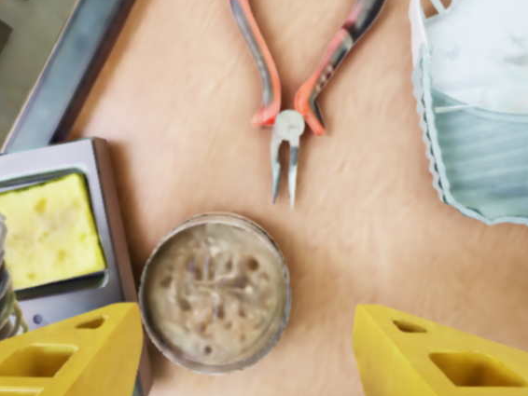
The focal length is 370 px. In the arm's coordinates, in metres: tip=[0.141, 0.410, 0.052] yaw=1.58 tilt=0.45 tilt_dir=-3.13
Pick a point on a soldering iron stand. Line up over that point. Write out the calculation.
Soldering iron stand: pixel (118, 273)
Where the gripper would land: (241, 260)
Gap right in the image ≈ -0.052 m
Gap up in the image ≈ -0.006 m
Image right, in the arm's axes = (cos(yaw), sin(yaw)) = (cos(1.58), sin(1.58)) = (-0.009, 1.000)
Image up, in the arm's axes = (-sin(yaw), cos(yaw)) = (-1.000, -0.009)
Move = gap right · image right + gap up · image up = -0.052 · (-0.009, 1.000) + (-0.006) · (-1.000, -0.009) = (0.006, -0.052) m
Goal = tip + move = (0.141, 0.410) + (0.006, -0.052) = (0.147, 0.358) m
Distance to move = √(0.006² + (-0.052)²) = 0.052 m
Already lined up (within 0.02 m)? 0.052 ≥ 0.02, so no
